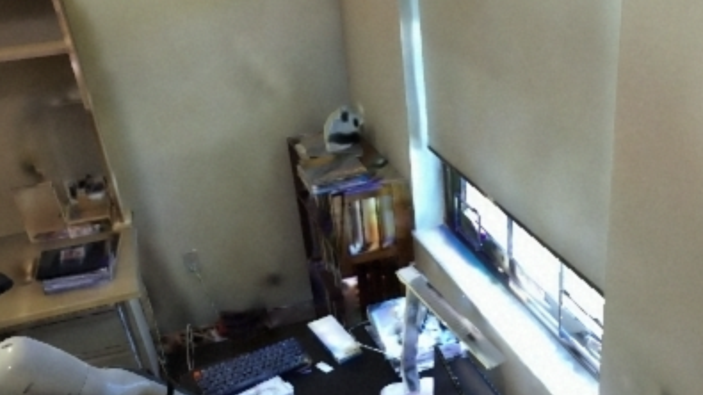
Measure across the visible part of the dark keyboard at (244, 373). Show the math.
Physical span ≈ 31.1 cm
Endpoints: (199, 390), (305, 351)
Apparent span = √((305 - 199)² + (390 - 351)²) = 113 px
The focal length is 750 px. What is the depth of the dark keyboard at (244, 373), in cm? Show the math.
Depth = focal length × physical span / apparent span = 750 × 31.1 / 113 = 206.4 cm
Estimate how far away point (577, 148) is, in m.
1.714
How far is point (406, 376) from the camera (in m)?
2.012
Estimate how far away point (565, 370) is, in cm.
204.2
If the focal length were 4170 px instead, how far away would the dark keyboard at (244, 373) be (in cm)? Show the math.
Depth = focal length × physical span / apparent span = 4170 × 31.1 / 113 = 1147.7 cm
